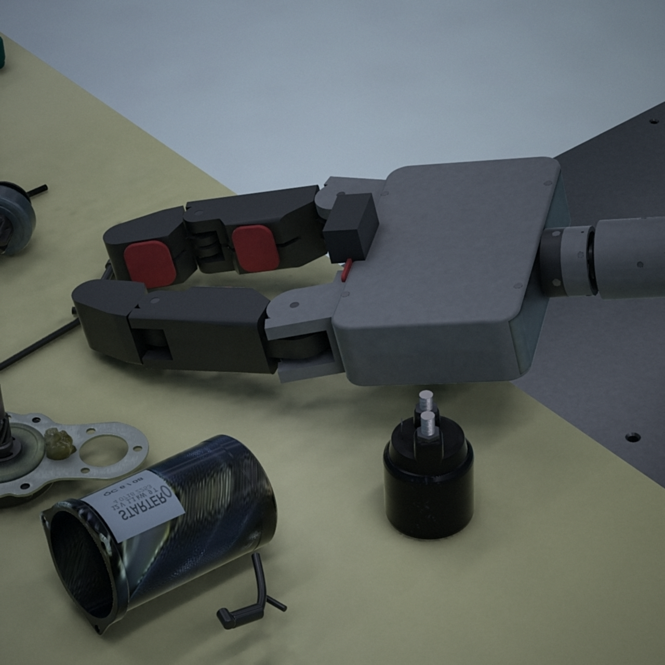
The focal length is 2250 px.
What is the depth value of the spot at x=201, y=567? I need it in feet. Tell me briefly. Answer: 4.0 feet.
Is the spot at x=38, y=164 at a shallower depth than the black solenoid located at x=438, y=509? True or false? Answer: False
What depth would a depth sensor at the camera report for the spot at x=62, y=519? I need it in feet. Tell me briefly. Answer: Close to 4.1 feet.
